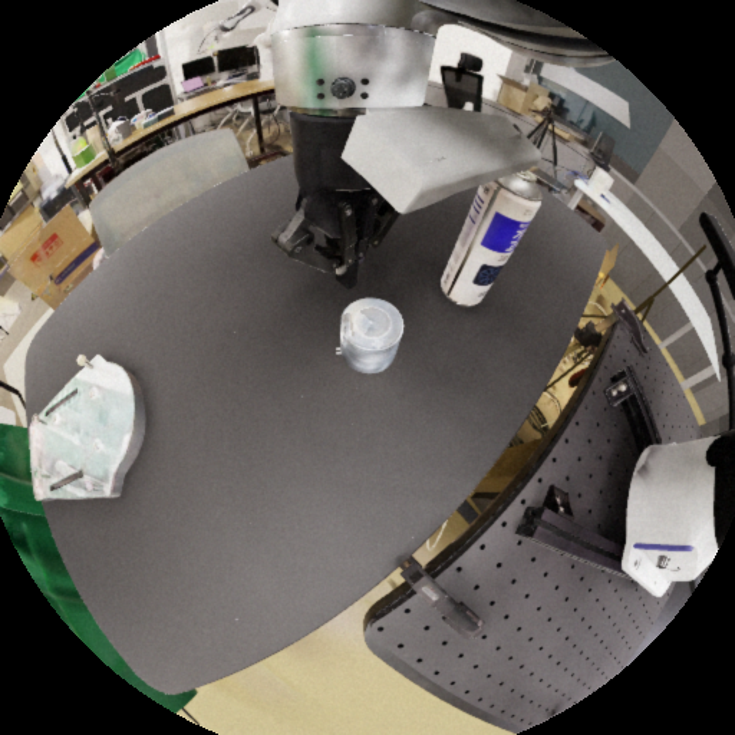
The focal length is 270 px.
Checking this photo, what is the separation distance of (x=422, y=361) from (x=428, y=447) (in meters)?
0.092

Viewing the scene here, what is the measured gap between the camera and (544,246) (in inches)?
16.17

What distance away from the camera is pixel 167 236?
0.356 meters

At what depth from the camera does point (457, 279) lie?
29.2 cm

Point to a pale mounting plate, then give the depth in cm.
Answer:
(89, 450), 19.0 cm

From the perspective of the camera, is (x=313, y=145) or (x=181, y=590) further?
(x=181, y=590)

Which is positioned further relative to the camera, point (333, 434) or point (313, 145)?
point (333, 434)

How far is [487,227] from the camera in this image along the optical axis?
0.216 metres

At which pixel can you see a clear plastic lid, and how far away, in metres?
(369,317), 0.246 metres

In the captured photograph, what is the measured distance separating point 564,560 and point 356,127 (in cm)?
38.0

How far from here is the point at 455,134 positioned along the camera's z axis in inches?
3.10

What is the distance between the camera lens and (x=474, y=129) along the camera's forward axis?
8.6cm

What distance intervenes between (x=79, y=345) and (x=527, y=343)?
0.669m

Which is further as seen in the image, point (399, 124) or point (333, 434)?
point (333, 434)

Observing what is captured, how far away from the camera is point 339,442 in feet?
0.813

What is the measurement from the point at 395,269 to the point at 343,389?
0.177m

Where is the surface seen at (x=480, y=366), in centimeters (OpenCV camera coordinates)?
(12.8, -0.1, 29.2)

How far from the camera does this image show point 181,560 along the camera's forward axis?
18.0cm

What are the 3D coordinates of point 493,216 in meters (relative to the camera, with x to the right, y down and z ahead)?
(0.114, -0.137, 0.203)
